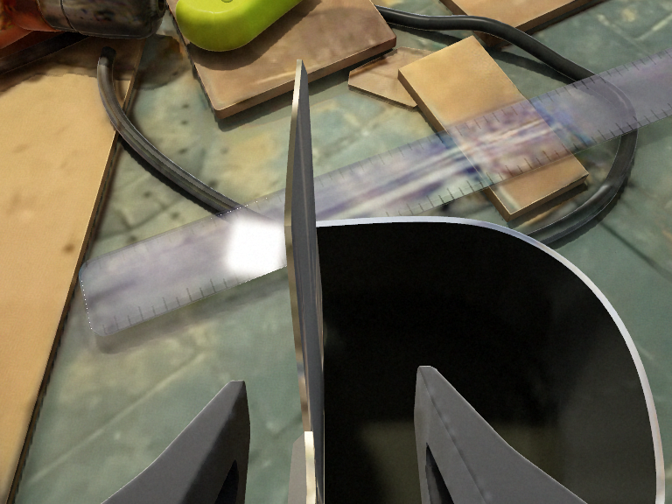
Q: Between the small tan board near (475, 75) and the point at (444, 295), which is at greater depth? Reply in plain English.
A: Between the point at (444, 295) and the small tan board near (475, 75), the one that lies farther from the camera is the small tan board near (475, 75).
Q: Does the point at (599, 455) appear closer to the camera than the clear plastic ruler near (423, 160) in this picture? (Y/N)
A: Y
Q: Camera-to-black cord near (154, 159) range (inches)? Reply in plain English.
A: The camera's distance to the black cord near (154, 159) comes out to 10.6 in.
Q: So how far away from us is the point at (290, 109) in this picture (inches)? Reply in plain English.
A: The point at (290, 109) appears at a camera distance of 11.6 in.
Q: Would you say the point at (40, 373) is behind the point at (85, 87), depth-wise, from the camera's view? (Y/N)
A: N
